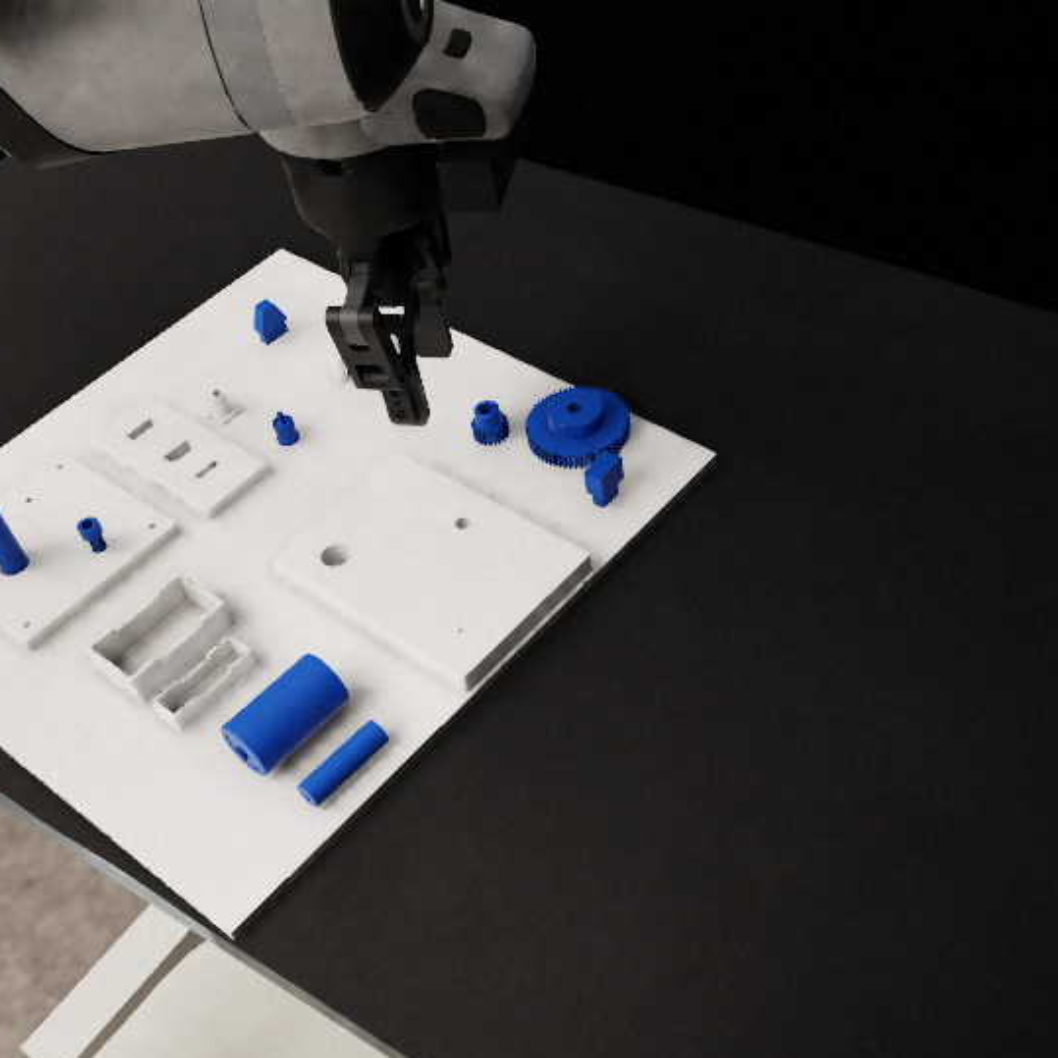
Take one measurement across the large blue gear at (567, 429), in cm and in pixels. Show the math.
Physical size ≈ 6.2 cm
Endpoints: (527, 437), (629, 417)
Apparent size = sqrt((629 - 527)^2 + (437 - 417)^2) = 104 px
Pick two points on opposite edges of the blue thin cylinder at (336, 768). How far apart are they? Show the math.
Physical size ≈ 5.1 cm
Endpoints: (304, 798), (381, 728)
Apparent size = sqrt((381 - 304)^2 + (798 - 728)^2) = 104 px
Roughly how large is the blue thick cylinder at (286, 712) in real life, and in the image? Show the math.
Physical size ≈ 6.3 cm
Endpoints: (237, 757), (333, 670)
Apparent size = sqrt((333 - 237)^2 + (757 - 670)^2) = 130 px
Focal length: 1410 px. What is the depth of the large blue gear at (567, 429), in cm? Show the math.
Depth = focal length * physical size / apparent size = 1410 * 6.2 / 104 = 84.1 cm
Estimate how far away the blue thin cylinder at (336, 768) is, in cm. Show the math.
Depth = focal length * physical size / apparent size = 1410 * 5.1 / 104 = 69.1 cm
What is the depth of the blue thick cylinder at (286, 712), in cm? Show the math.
Depth = focal length * physical size / apparent size = 1410 * 6.3 / 130 = 68.3 cm
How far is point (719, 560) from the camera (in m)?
0.78
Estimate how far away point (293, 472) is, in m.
0.85
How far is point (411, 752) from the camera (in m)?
0.71
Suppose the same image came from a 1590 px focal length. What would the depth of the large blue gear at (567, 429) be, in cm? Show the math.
Depth = focal length * physical size / apparent size = 1590 * 6.2 / 104 = 94.8 cm
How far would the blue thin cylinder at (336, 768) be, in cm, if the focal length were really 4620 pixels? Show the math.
Depth = focal length * physical size / apparent size = 4620 * 5.1 / 104 = 226.6 cm
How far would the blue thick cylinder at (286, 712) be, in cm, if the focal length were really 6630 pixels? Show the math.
Depth = focal length * physical size / apparent size = 6630 * 6.3 / 130 = 321.3 cm
